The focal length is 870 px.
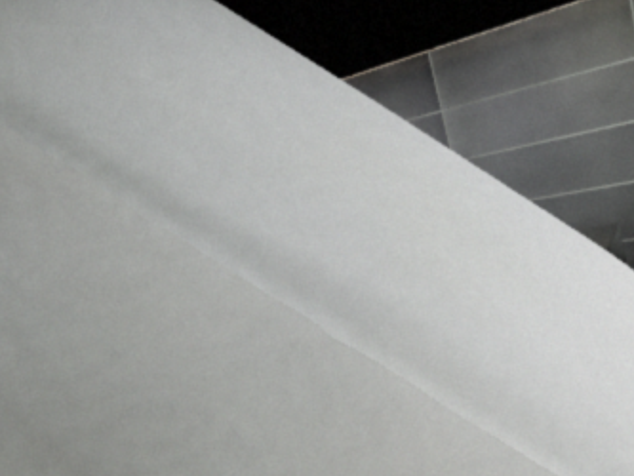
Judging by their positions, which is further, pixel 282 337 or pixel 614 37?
pixel 614 37

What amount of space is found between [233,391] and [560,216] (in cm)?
154.1

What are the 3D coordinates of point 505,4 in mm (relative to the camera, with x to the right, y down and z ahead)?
(271, -333, 1280)

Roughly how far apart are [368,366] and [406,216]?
1.47 inches

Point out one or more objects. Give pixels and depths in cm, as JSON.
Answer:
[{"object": "tissue roll", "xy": [337, 463], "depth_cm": 20.6}]

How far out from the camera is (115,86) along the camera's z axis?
0.205 meters

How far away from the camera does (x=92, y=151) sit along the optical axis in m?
0.204

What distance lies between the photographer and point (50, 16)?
0.676 feet

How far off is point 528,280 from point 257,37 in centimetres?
9.3

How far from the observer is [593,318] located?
0.220m

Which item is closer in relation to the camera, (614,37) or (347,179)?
(347,179)

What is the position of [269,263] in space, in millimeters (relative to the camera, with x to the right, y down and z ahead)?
(-11, 6, 206)

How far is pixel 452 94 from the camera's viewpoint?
175.4cm

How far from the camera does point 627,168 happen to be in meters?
1.568

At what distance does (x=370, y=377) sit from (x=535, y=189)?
5.056 ft

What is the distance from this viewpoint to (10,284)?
206 millimetres

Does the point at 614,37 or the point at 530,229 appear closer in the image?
the point at 530,229

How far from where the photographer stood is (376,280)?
0.206 metres
